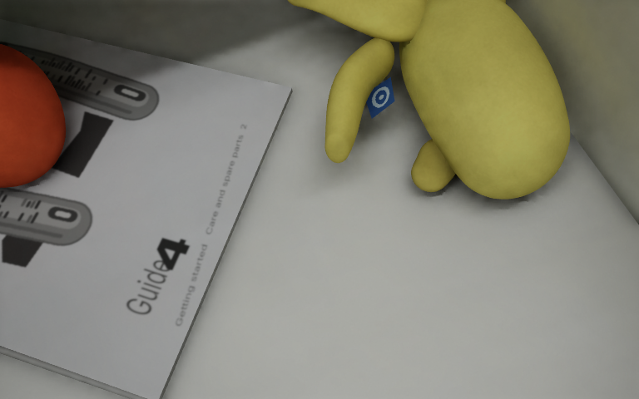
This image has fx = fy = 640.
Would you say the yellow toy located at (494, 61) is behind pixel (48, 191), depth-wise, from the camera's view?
no
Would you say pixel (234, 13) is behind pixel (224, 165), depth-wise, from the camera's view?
yes
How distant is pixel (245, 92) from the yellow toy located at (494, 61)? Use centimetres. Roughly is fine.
11
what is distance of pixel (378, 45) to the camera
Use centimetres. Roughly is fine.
24
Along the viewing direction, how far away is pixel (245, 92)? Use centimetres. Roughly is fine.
28
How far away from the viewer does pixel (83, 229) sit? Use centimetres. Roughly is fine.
25
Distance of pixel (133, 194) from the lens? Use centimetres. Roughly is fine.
26
